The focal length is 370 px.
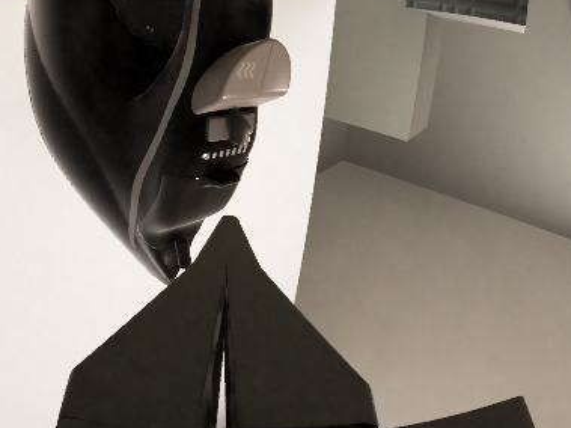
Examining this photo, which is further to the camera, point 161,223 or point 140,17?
point 161,223

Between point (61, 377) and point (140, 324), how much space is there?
895 millimetres

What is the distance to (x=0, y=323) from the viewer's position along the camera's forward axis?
1.766 ft

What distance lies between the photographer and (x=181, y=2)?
0.494ft

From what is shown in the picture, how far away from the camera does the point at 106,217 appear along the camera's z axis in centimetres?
20.1

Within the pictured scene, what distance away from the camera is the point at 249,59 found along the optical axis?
116mm

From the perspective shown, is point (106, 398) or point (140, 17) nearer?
point (106, 398)

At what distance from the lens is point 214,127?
0.139m

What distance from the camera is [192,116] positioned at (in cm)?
13.5

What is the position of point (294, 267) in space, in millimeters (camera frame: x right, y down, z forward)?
(38, 217, 1497)

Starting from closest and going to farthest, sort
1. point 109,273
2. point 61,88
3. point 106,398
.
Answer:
1. point 106,398
2. point 61,88
3. point 109,273

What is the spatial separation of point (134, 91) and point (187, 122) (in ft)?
0.136

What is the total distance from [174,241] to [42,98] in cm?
11.0

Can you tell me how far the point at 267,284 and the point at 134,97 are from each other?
12.1 centimetres

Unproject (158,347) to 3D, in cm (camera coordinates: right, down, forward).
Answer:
(-1.9, 2.1, 5.2)

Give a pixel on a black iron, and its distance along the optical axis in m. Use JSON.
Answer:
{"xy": [177, 58], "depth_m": 0.126}

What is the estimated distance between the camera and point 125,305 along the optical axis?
0.803 metres

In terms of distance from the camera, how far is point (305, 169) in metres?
1.270
